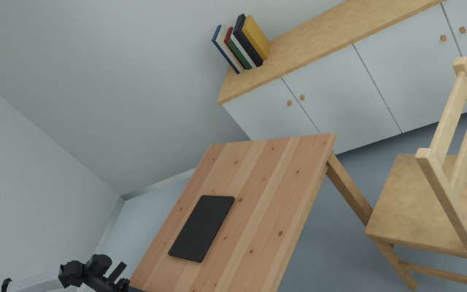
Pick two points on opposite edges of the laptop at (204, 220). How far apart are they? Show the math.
True span ≈ 30.5 cm
Edge pixels: (184, 259), (218, 195)
Span in the image = √((218 − 184)² + (259 − 195)²) = 72 px
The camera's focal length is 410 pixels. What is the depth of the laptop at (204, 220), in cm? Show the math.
Depth = focal length × true span / span in the image = 410 × 30.5 / 72 = 173.7 cm
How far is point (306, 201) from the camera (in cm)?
147.6
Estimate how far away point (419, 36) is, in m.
1.895
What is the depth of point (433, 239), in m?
1.397
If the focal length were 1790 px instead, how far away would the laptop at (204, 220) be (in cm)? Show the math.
Depth = focal length × true span / span in the image = 1790 × 30.5 / 72 = 758.3 cm
